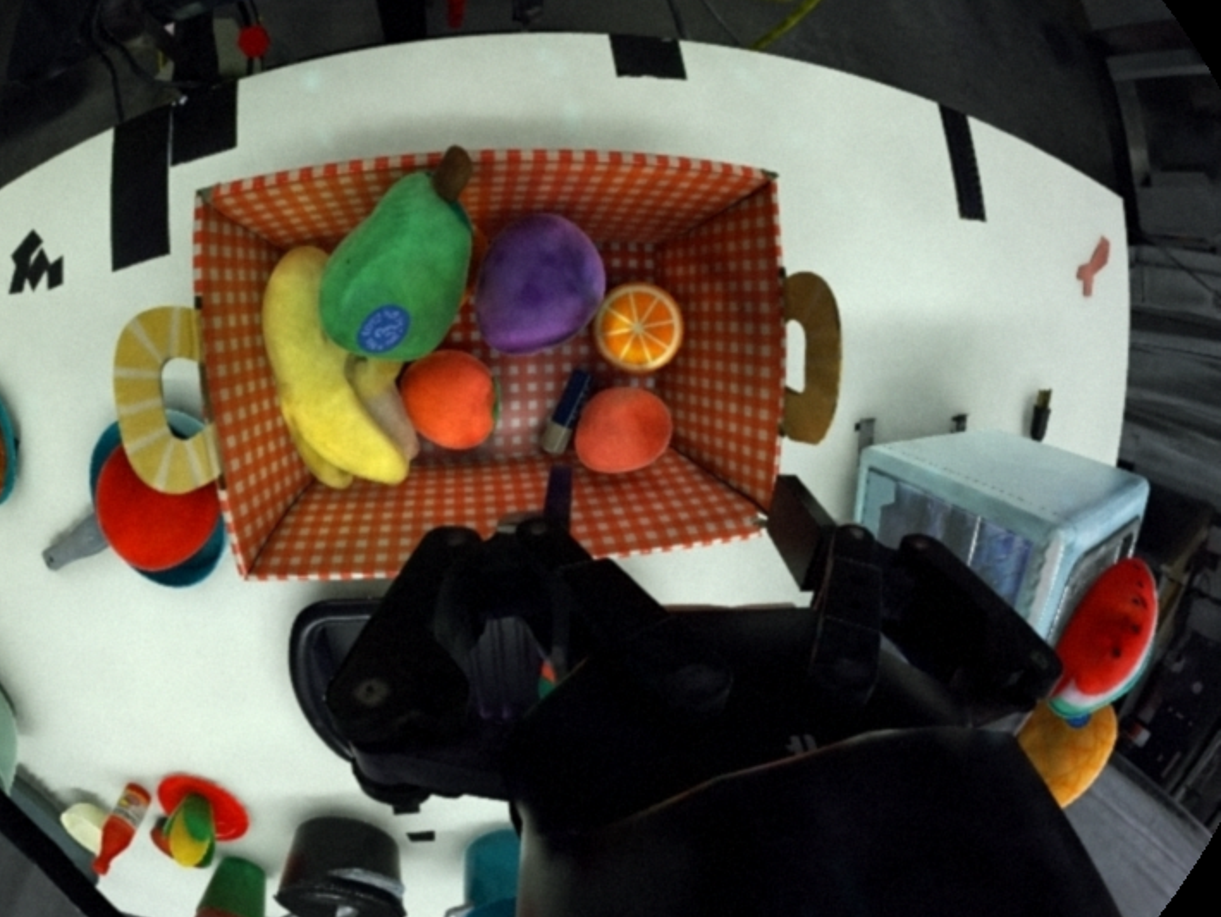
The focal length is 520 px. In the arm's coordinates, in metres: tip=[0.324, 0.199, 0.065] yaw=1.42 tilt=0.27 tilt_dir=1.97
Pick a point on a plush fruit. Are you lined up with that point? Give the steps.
Plush fruit: at (613, 436)
Going straight down, the gripper lands at: (601, 434)
Gap right in the image ≈ 0.004 m
Gap up in the image ≈ 0.001 m
Image right, in the arm's axes = (cos(yaw), sin(yaw)) = (cos(1.42), sin(1.42)) = (0.150, 0.989)
Image up, in the arm's axes = (-sin(yaw), cos(yaw)) = (-0.989, 0.150)
Move = gap right * image right + gap up * image up = 0.004 * (0.150, 0.989) + 0.001 * (-0.989, 0.150) = (0.000, 0.004) m
Target = tip + move = (0.324, 0.199) + (0.000, 0.004) = (0.324, 0.203) m
Length of the move = sqrt(0.000^2 + 0.004^2) = 0.004 m
Lined up (within 0.02 m)? 0.004 < 0.02, so yes
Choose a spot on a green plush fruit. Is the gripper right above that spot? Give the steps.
Green plush fruit: at (418, 219)
Going straight down, the gripper lands at: (601, 434)
Gap right in the image ≈ -0.085 m
Gap up in the image ≈ 0.090 m
Image right, in the arm's axes = (cos(yaw), sin(yaw)) = (cos(1.42), sin(1.42)) = (0.150, 0.989)
Image up, in the arm's axes = (-sin(yaw), cos(yaw)) = (-0.989, 0.150)
Move = gap right * image right + gap up * image up = -0.085 * (0.150, 0.989) + 0.090 * (-0.989, 0.150) = (-0.102, -0.071) m
Target = tip + move = (0.324, 0.199) + (-0.102, -0.071) = (0.222, 0.128) m
Length of the move = sqrt((-0.102)^2 + (-0.071)^2) = 0.124 m
Lined up (within 0.02 m)? 0.124 >= 0.02, so no
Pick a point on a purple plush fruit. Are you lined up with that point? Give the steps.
Purple plush fruit: at (523, 277)
Going straight down, the gripper lands at: (601, 434)
Gap right in the image ≈ -0.041 m
Gap up in the image ≈ 0.073 m
Image right, in the arm's axes = (cos(yaw), sin(yaw)) = (cos(1.42), sin(1.42)) = (0.150, 0.989)
Image up, in the arm's axes = (-sin(yaw), cos(yaw)) = (-0.989, 0.150)
Move = gap right * image right + gap up * image up = -0.041 * (0.150, 0.989) + 0.073 * (-0.989, 0.150) = (-0.078, -0.030) m
Target = tip + move = (0.324, 0.199) + (-0.078, -0.030) = (0.246, 0.169) m
Length of the move = sqrt((-0.078)^2 + (-0.030)^2) = 0.084 m
Lined up (within 0.02 m)? 0.084 >= 0.02, so no
